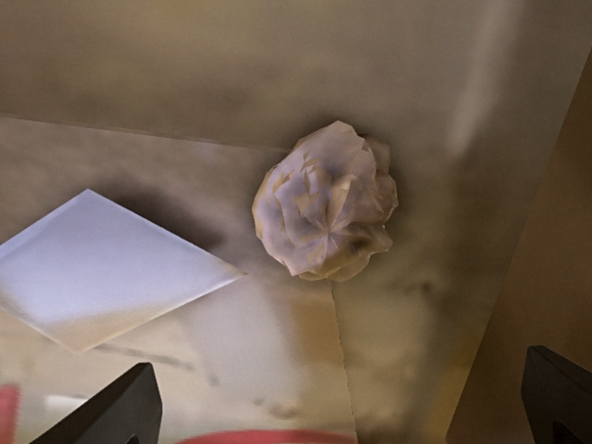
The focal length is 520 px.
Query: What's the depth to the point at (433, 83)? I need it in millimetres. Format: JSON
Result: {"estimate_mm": 170}
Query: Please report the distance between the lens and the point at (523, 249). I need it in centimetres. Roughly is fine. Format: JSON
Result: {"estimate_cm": 20}
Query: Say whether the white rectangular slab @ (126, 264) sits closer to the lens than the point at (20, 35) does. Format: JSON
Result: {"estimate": false}
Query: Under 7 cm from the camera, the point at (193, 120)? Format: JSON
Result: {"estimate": false}
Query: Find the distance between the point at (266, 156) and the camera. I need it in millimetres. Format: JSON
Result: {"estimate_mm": 184}
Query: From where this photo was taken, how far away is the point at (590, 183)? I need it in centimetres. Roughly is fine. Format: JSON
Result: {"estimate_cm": 16}
